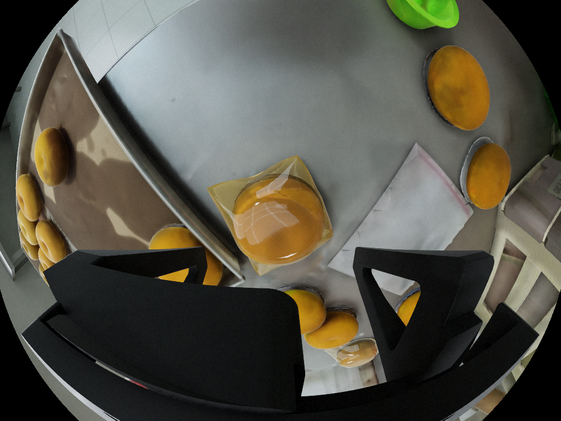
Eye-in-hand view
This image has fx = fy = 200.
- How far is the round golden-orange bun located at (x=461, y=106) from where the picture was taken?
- 107 millimeters
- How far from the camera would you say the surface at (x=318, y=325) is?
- 223 millimeters
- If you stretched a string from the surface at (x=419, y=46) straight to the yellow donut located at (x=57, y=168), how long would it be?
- 416 millimeters
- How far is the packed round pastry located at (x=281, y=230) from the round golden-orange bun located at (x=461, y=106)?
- 195 millimeters
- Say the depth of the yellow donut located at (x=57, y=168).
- 129 millimeters
